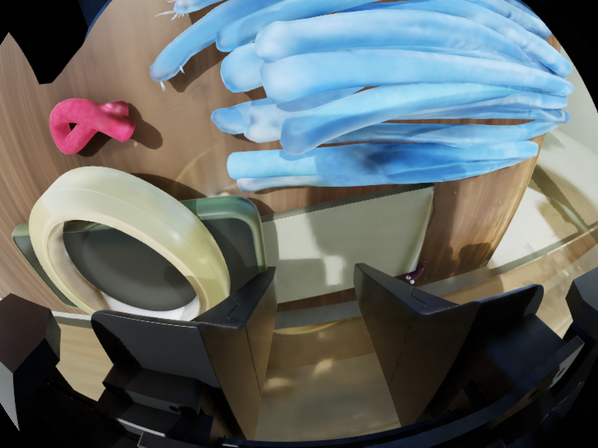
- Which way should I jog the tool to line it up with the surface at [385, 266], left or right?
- Right
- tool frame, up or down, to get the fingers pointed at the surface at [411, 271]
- Down
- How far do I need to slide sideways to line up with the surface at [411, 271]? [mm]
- Right 60 millimetres
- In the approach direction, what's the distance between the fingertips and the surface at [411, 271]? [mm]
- 18 millimetres
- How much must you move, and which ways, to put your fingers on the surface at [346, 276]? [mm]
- Right 18 millimetres, down 8 millimetres, forward 13 millimetres
